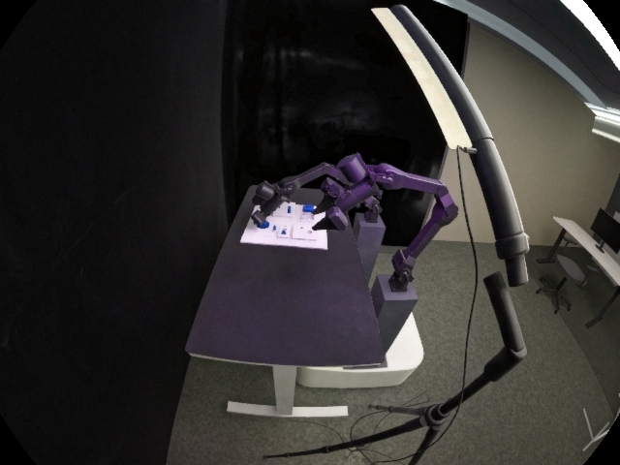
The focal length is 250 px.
Distance from camera: which is greater, the light stand at column 408, row 35 or point column 249, row 283? Answer: point column 249, row 283
Distance from camera: which is greater, point column 411, row 365 or point column 325, row 340? Answer: point column 411, row 365
Distance from camera: which is greater, point column 254, row 404 or point column 447, row 344? Answer: point column 447, row 344
